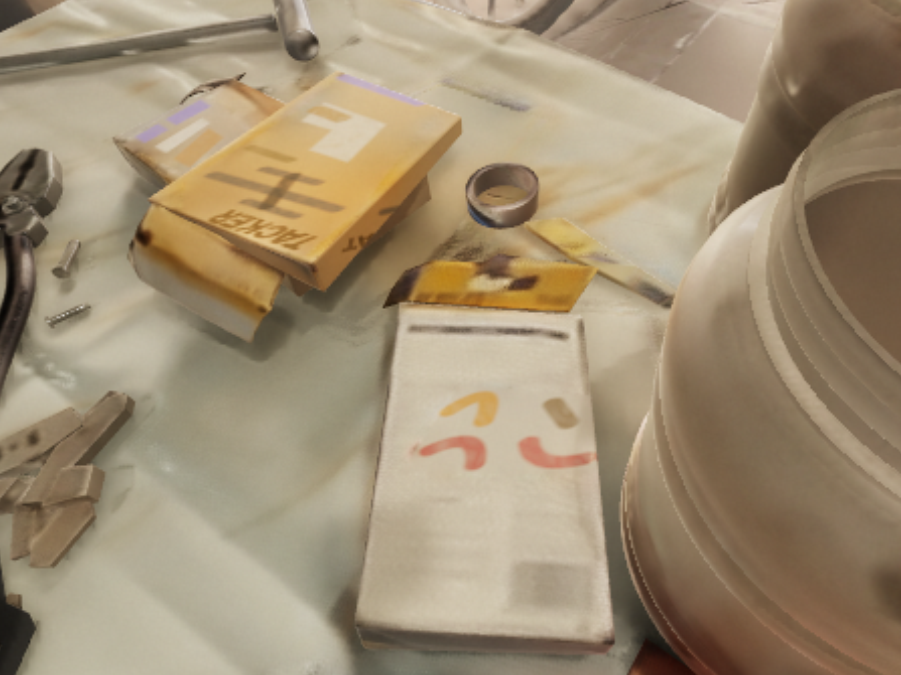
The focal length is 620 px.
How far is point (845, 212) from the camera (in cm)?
22.3
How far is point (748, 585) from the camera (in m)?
0.164
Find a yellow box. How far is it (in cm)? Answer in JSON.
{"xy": [369, 136], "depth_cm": 39.8}
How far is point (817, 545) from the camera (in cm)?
13.5
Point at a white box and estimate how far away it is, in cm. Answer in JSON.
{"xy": [506, 506], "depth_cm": 27.7}
